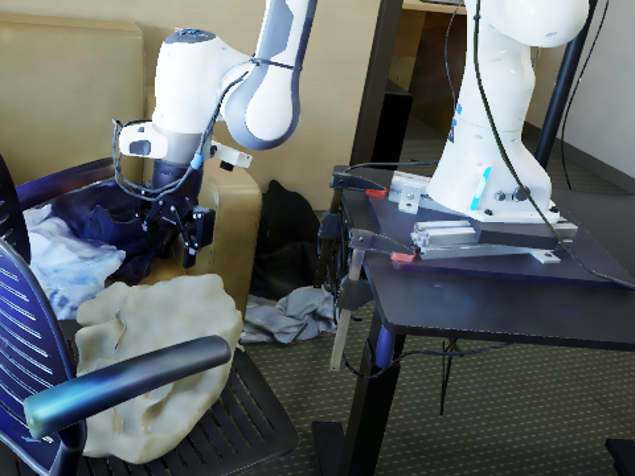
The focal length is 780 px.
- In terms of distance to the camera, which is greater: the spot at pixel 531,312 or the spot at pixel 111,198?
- The spot at pixel 111,198.
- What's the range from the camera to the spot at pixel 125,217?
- 160 centimetres.
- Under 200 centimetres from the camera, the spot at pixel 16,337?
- Yep.
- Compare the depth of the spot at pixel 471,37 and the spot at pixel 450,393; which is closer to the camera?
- The spot at pixel 471,37.
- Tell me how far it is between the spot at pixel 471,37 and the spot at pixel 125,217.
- 79 centimetres.
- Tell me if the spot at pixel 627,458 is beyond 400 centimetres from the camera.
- Nope.
